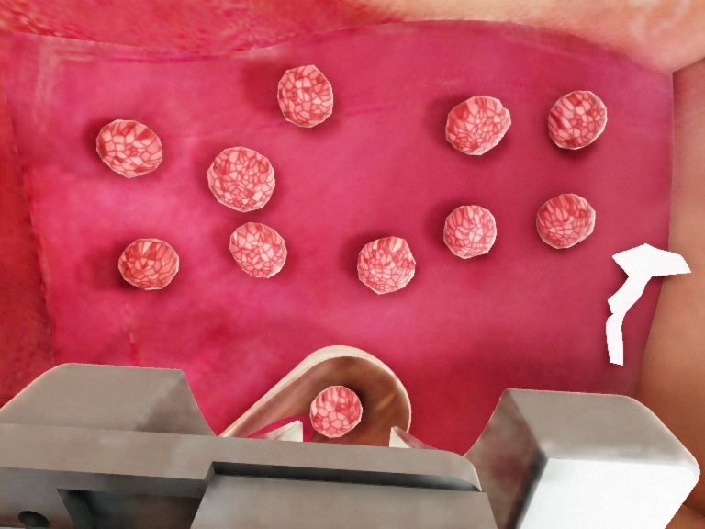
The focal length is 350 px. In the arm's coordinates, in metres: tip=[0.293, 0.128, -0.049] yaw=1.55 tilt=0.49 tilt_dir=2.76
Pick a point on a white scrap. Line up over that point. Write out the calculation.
White scrap: at (670, 263)
Where the gripper would land: (333, 391)
Offset right in the image ≈ 0.183 m
Offset up in the image ≈ 0.083 m
Image right, in the arm's axes = (cos(yaw), sin(yaw)) = (cos(1.55), sin(1.55)) = (0.021, 1.000)
Image up, in the arm's axes = (-sin(yaw), cos(yaw)) = (-1.000, 0.021)
Move = offset right × image right + offset up × image up = 0.183 × (0.021, 1.000) + 0.083 × (-1.000, 0.021) = (-0.079, 0.185) m
Target = tip + move = (0.293, 0.128) + (-0.079, 0.185) = (0.214, 0.313) m
Distance to move = √((-0.079)² + 0.185²) = 0.201 m
Lined up before moving (within 0.02 m)? 0.201 ≥ 0.02, so no
